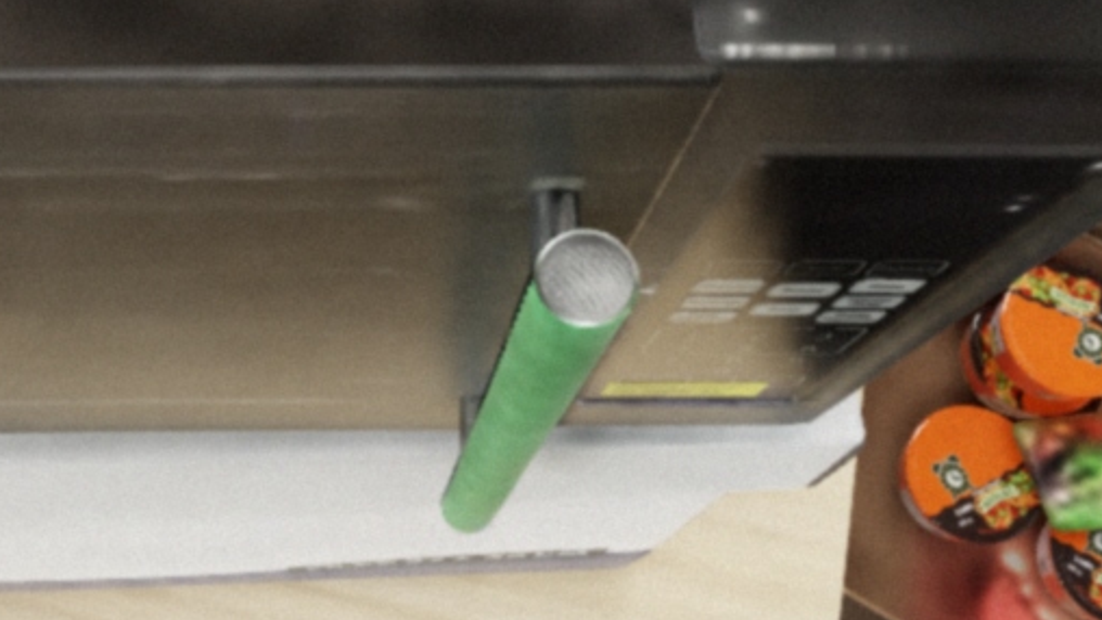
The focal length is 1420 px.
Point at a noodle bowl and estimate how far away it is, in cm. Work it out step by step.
Position in the image: (1085, 356)
Opposite edges: (1066, 264), (1066, 401)
Span in the image = 401 - 264 = 137 px
Real span: about 14.1 cm
Depth = focal length * real span / span in the image = 1420 * 14.1 / 137 = 146.1 cm
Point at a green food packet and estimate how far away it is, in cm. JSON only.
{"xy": [1087, 475], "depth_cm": 140.9}
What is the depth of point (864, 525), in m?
1.490
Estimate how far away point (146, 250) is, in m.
0.250
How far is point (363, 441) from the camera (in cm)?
41.6
